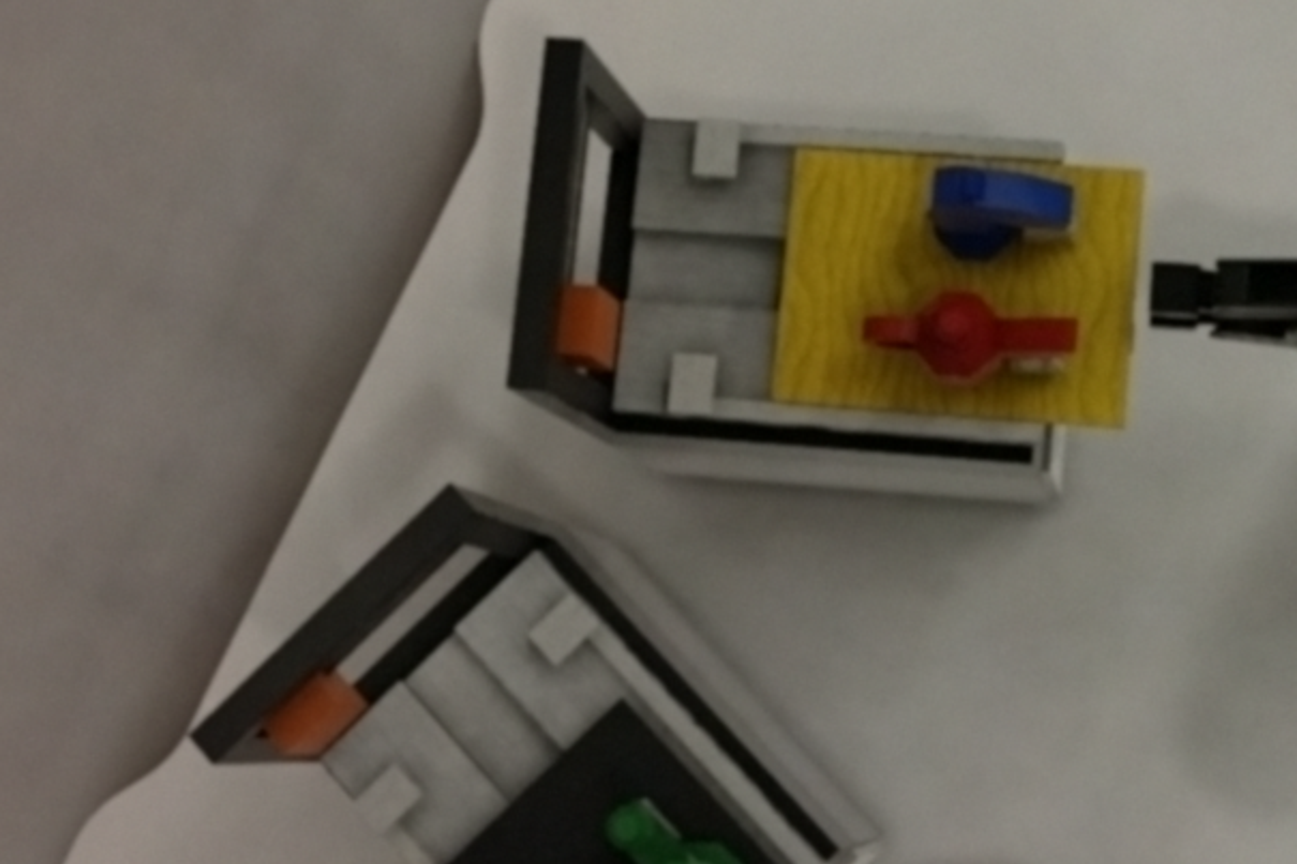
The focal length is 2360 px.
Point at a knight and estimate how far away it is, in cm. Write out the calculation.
Location: (1004, 204)
Edges: (926, 209), (1071, 222)
Apparent span = √((1071 − 926)² + (222 − 209)²) = 146 px
True span ≈ 5.1 cm
Distance from the camera = focal length × true span ÷ apparent span = 2360 × 5.1 ÷ 146 = 82.4 cm
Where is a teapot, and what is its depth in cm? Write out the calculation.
Location: (963, 335)
Edges: (865, 317), (1044, 360)
Apparent span = √((1044 − 865)² + (360 − 317)²) = 184 px
True span ≈ 6.5 cm
Distance from the camera = focal length × true span ÷ apparent span = 2360 × 6.5 ÷ 184 = 83.4 cm
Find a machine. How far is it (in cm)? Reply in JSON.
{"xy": [697, 273], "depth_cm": 89.4}
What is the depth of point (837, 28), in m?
1.072
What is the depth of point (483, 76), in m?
1.093
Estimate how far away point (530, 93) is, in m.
1.088
